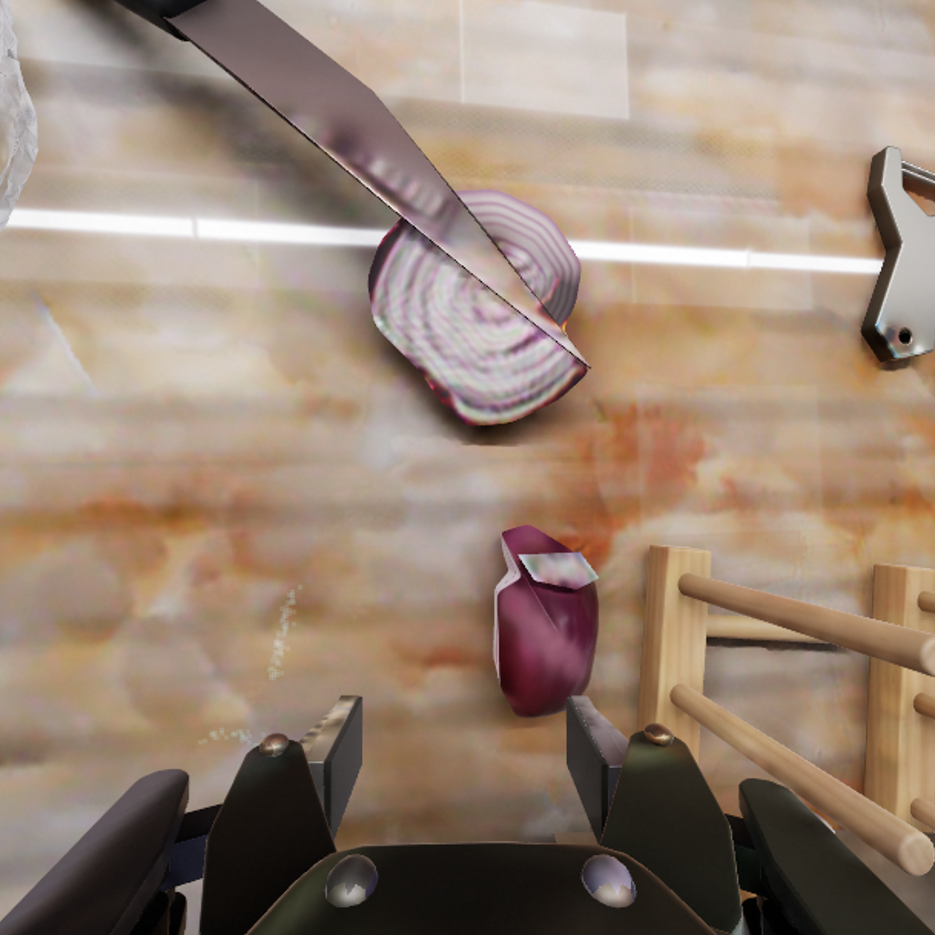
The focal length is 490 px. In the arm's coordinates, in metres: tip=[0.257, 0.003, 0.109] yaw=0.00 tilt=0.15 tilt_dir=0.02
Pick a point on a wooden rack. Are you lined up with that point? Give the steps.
Wooden rack: at (900, 791)
Where the gripper would land: (446, 667)
Gap right in the image ≈ 0.191 m
Gap up in the image ≈ -0.055 m
Image right, in the arm's axes = (cos(yaw), sin(yaw)) = (cos(0.00), sin(0.00)) = (1.000, 0.000)
Image up, in the arm's axes = (-sin(yaw), cos(yaw)) = (0.000, 1.000)
Move = gap right × image right + gap up × image up = 0.191 × (1.000, 0.000) + (-0.055) × (0.000, 1.000) = (0.191, -0.055) m
New position = tip + move = (0.257, 0.003) + (0.191, -0.055) = (0.448, -0.052) m
Distance to move = √(0.191² + (-0.055)²) = 0.199 m
Lined up (within 0.02 m)? 0.199 ≥ 0.02, so no
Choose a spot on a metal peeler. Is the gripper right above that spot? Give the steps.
Metal peeler: at (918, 270)
Where the gripper would land: (446, 667)
Gap right in the image ≈ 0.219 m
Gap up in the image ≈ 0.174 m
Image right, in the arm's axes = (cos(yaw), sin(yaw)) = (cos(0.00), sin(0.00)) = (1.000, 0.000)
Image up, in the arm's axes = (-sin(yaw), cos(yaw)) = (0.000, 1.000)
Move = gap right × image right + gap up × image up = 0.219 × (1.000, 0.000) + 0.174 × (0.000, 1.000) = (0.219, 0.174) m
New position = tip + move = (0.257, 0.003) + (0.219, 0.174) = (0.476, 0.177) m
Distance to move = √(0.219² + 0.174²) = 0.280 m
Lined up (within 0.02 m)? 0.280 ≥ 0.02, so no
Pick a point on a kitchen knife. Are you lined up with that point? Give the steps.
Kitchen knife: at (243, 26)
Where the gripper would land: (446, 667)
Gap right in the image ≈ -0.074 m
Gap up in the image ≈ 0.224 m
Image right, in the arm's axes = (cos(yaw), sin(yaw)) = (cos(0.00), sin(0.00)) = (1.000, 0.000)
Image up, in the arm's axes = (-sin(yaw), cos(yaw)) = (0.000, 1.000)
Move = gap right × image right + gap up × image up = -0.074 × (1.000, 0.000) + 0.224 × (0.000, 1.000) = (-0.074, 0.224) m
New position = tip + move = (0.257, 0.003) + (-0.074, 0.224) = (0.183, 0.227) m
Distance to move = √((-0.074)² + 0.224²) = 0.236 m
Lined up (within 0.02 m)? 0.236 ≥ 0.02, so no
